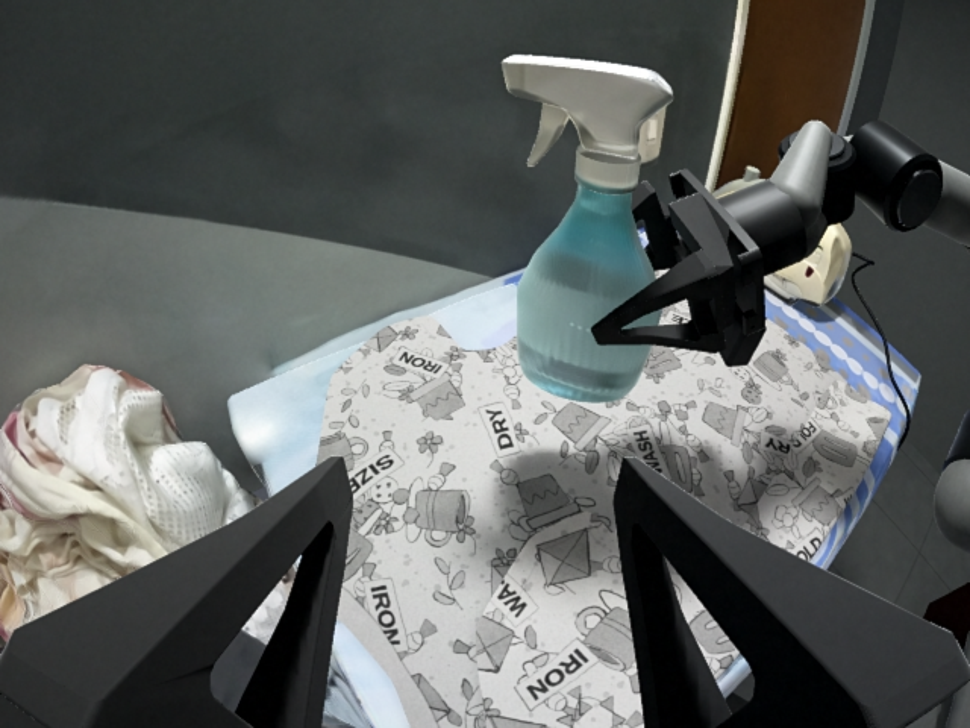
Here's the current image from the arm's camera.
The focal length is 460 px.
Measured at the fingertips, my distance to the white open knit cloth at (211, 498) is 44 cm.
Measured at the fingertips, my distance to the turquoise spray bottle at (600, 229) is 18 cm.
Measured at the fingertips, my distance to pixel (657, 316) is 20 cm.
Measured at the fingertips, my distance to pixel (394, 504) is 30 cm.
Measured at the fingertips, my distance to pixel (603, 712) is 28 cm.
